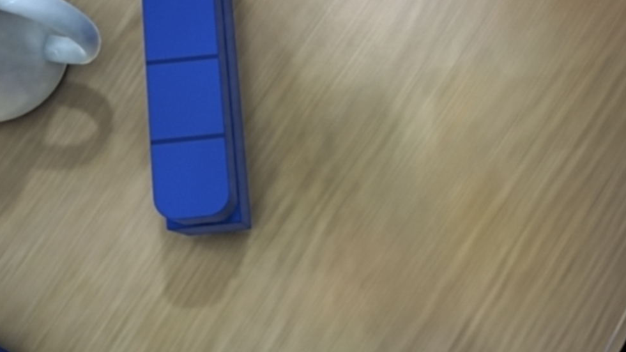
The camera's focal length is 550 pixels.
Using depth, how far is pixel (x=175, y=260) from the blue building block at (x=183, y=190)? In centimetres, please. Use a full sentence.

The actual distance between pixel (x=175, y=260) and the blue building block at (x=183, y=190) is close to 6.5 centimetres.

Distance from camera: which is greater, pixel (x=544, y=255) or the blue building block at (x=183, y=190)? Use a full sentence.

Of the two, pixel (x=544, y=255) and the blue building block at (x=183, y=190), the farther is pixel (x=544, y=255).

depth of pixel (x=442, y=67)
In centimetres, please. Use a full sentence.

The distance between the lens and pixel (x=442, y=67) is 27.5 centimetres.

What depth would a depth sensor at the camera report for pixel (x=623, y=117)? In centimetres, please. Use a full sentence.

From the viewpoint of this photo, pixel (x=623, y=117) is 27.0 centimetres away.

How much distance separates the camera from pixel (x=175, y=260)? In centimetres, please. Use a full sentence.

Pixel (x=175, y=260) has a depth from the camera of 25.9 centimetres.

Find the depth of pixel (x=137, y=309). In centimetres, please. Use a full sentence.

The z-distance from the camera to pixel (x=137, y=309) is 25.5 centimetres.

